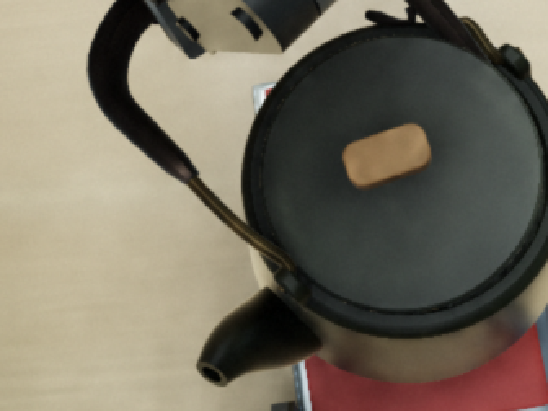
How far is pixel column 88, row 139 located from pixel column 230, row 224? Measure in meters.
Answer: 0.118 meters.
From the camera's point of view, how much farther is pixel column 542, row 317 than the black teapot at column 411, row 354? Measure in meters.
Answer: 0.043 meters.
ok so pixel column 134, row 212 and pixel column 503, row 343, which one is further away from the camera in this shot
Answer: Pixel column 134, row 212.
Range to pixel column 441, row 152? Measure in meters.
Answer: 0.194 meters.
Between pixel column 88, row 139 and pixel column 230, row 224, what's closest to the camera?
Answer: Pixel column 230, row 224.
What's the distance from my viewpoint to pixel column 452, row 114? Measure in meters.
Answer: 0.195 meters.
